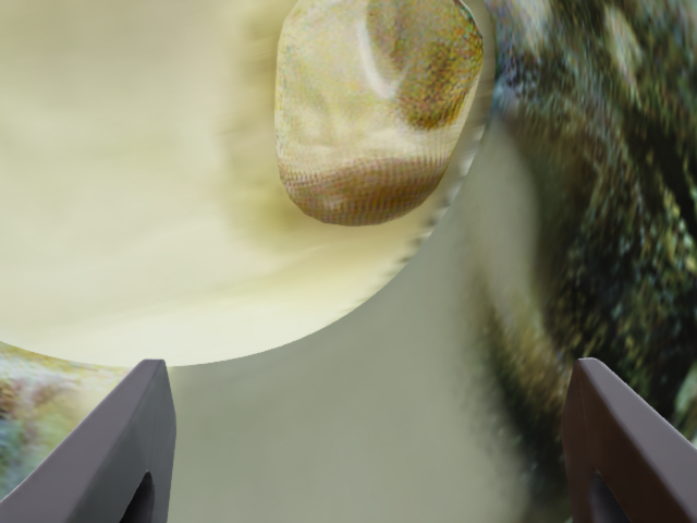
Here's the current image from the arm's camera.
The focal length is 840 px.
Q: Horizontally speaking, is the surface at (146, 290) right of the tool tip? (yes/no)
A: no
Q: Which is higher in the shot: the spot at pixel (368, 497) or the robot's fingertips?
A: the robot's fingertips
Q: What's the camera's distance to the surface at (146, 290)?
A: 253 mm
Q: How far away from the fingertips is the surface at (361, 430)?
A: 119 mm
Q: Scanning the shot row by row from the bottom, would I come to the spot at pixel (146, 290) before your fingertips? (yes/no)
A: no
